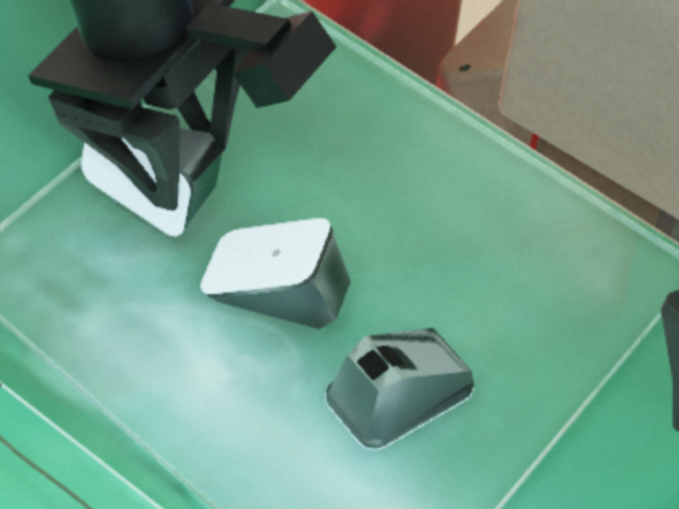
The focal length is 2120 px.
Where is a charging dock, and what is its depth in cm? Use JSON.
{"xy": [269, 275], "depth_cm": 107.7}
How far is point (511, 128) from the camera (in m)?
1.785
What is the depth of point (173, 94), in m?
1.042
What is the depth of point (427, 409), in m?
1.061
